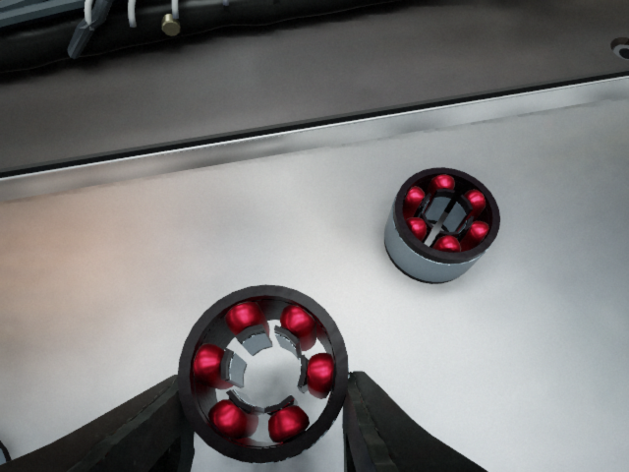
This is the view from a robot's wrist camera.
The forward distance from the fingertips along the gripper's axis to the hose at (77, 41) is 0.102m.
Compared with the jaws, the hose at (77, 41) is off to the left.
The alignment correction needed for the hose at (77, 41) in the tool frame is 0.083m left and 0.083m up.
